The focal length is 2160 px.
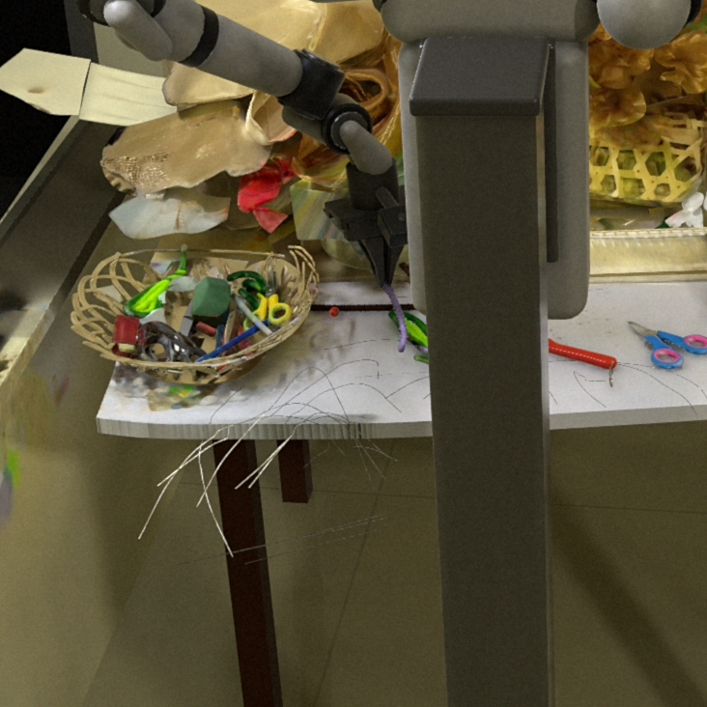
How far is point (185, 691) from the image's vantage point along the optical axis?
3.04 meters

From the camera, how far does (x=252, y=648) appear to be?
2.73 m

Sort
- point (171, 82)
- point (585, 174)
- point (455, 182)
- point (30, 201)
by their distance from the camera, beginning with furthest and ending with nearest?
1. point (30, 201)
2. point (171, 82)
3. point (585, 174)
4. point (455, 182)

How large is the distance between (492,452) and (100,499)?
47.33 inches

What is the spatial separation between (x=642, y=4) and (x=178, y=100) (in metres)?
0.81

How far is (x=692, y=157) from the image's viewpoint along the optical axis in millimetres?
2672

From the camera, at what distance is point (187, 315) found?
251.5 centimetres

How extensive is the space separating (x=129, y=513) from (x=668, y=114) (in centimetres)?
105.6

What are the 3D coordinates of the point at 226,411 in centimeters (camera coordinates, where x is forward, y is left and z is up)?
(238.2, 14.0, -6.5)

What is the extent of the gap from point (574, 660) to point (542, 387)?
1.18 metres

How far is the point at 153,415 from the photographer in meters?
2.38

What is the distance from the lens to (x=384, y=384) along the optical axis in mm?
2409

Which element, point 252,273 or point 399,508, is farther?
point 399,508

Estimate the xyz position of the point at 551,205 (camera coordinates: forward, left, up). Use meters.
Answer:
(1.969, -0.181, 0.135)

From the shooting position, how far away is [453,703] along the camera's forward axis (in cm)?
214.7

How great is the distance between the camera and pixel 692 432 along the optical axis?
3503 mm

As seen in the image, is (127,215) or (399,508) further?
(399,508)
